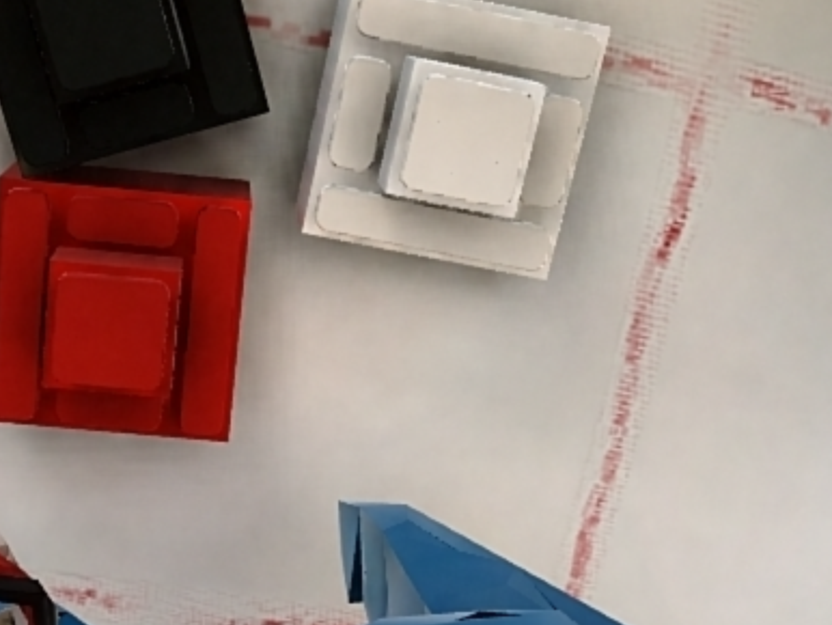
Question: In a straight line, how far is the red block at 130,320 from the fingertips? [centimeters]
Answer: Around 2.5 cm, I'd say.

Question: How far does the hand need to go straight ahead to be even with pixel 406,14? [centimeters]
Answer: It's 2.5 cm.

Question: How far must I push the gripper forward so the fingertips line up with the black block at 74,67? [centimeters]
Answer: Roughly 1.5 cm.

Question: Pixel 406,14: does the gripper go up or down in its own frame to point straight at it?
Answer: The gripper should go up.

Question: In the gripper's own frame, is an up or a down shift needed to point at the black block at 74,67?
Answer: Move the gripper up.

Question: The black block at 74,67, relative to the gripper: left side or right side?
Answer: Left for the black block at 74,67.

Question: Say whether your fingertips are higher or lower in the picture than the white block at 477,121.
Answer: The fingertips are lower in the picture.

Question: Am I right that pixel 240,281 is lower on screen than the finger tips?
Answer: No.

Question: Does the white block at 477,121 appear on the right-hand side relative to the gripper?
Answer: yes

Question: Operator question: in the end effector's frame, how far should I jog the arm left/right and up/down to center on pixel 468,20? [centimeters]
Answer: Move 3.2 cm right and 5.4 cm up.

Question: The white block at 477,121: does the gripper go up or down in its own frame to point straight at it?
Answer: Move up.

